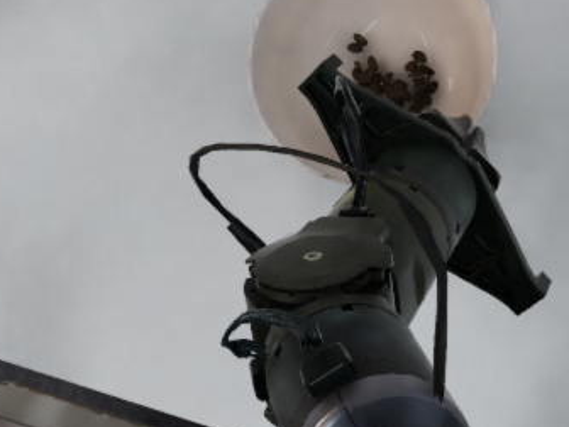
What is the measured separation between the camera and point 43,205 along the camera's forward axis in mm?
714

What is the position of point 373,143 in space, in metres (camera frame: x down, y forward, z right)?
(-0.036, 0.506, 0.045)

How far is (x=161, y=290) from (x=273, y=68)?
0.593ft

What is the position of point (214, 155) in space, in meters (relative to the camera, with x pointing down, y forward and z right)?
(-0.041, 0.695, -0.049)

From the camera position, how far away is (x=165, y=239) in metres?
0.70

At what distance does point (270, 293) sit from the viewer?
36.5 cm

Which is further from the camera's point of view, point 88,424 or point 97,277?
point 88,424

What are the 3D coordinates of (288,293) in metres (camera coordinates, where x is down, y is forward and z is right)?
(0.029, 0.360, 0.002)

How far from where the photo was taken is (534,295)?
0.50 m

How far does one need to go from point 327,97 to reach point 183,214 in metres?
0.22

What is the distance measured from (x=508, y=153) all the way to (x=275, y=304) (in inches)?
13.43

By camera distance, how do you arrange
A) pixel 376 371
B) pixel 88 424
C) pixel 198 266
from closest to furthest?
pixel 376 371 < pixel 198 266 < pixel 88 424

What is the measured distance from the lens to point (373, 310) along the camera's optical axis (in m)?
0.34

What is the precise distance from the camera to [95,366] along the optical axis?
698mm

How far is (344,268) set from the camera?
1.188 feet

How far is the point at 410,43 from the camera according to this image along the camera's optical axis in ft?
2.10

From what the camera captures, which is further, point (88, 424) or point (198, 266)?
point (88, 424)

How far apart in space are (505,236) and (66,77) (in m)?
0.36

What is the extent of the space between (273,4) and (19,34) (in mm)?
228

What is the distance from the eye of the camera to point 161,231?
2.288 feet

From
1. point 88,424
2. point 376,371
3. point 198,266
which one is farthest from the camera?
point 88,424

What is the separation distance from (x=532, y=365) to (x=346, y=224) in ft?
0.96
